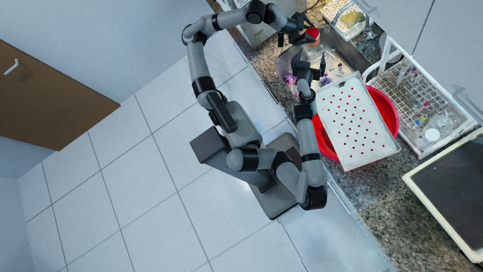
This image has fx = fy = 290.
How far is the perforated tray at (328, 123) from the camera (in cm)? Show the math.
Physical size: about 36.5 cm
Edge pixels: (335, 80), (373, 161)
Apparent size = sqrt((373 - 335)^2 + (161 - 80)^2) = 89 px
Distance = focal length * physical size / apparent size = 290 * 36.5 / 89 = 118.9 cm
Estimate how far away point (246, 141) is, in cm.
112.5
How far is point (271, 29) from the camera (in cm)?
149.4
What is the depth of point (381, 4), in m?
0.683
